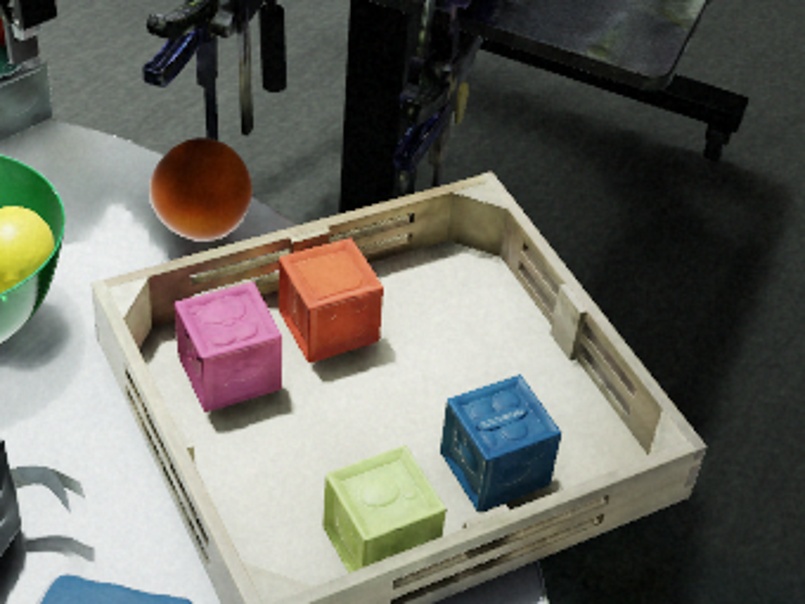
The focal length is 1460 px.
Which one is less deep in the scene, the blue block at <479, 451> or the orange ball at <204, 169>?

blue block

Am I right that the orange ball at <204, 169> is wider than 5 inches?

no

